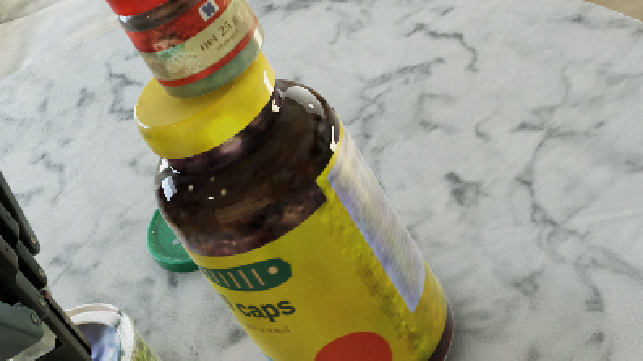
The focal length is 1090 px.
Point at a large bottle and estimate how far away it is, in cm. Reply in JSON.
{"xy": [302, 214], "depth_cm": 40.3}
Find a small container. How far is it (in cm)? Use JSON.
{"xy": [187, 57], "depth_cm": 39.1}
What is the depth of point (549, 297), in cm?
45.7
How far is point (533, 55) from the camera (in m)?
0.597
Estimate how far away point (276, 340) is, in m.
0.435
